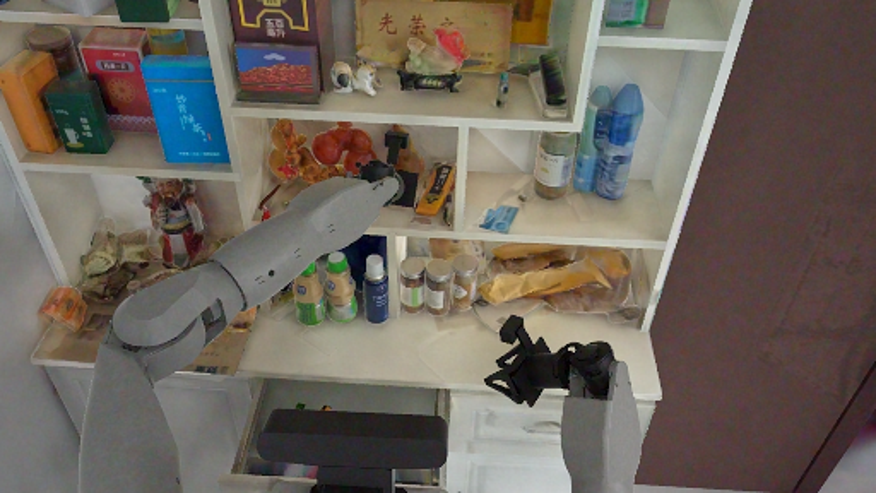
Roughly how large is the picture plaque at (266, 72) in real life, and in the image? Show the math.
Actual size ≈ 13.7 cm
Opposite edges: (237, 71), (317, 75)
Size in the image = √((317 - 237)² + (75 - 71)²) = 80 px
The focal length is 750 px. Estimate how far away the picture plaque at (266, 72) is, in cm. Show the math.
Depth = focal length × actual size / size in the image = 750 × 13.7 / 80 = 128.4 cm
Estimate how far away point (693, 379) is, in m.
2.016
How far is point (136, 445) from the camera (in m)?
0.867
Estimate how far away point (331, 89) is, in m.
1.330
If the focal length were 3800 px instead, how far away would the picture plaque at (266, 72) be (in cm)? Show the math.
Depth = focal length × actual size / size in the image = 3800 × 13.7 / 80 = 650.8 cm
